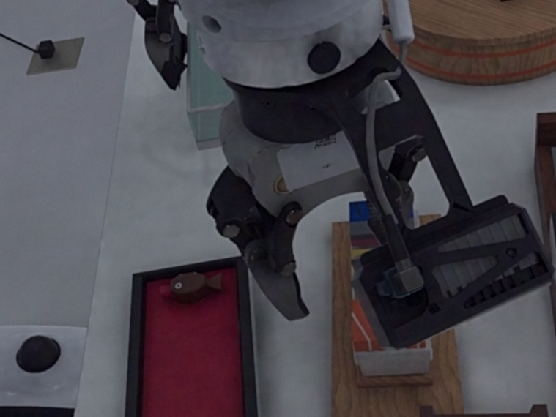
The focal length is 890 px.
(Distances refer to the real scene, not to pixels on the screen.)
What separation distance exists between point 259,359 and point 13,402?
1.606 ft

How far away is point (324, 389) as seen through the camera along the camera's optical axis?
52.0 cm

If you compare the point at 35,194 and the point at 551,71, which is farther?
the point at 35,194

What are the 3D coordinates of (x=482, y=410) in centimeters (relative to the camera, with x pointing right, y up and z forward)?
(11.3, -11.2, 49.4)

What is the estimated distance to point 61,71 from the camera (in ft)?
6.742

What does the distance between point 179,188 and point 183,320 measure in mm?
135

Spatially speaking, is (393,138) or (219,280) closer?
(393,138)

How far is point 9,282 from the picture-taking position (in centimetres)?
159.7

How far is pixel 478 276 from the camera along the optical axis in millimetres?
324

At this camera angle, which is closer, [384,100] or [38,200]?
[384,100]

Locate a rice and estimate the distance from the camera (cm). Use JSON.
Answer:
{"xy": [390, 363], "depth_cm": 48.9}

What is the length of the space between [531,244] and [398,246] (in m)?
0.057

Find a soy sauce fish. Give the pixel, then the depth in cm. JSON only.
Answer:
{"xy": [190, 292], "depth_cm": 55.9}

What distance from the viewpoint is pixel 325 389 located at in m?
0.520

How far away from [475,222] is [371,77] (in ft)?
0.225

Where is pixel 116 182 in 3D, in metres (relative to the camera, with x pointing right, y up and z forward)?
(-0.124, 0.020, 0.679)

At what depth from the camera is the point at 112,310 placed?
58.9cm

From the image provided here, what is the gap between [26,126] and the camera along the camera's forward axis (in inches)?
75.78

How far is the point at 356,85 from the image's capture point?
340 mm
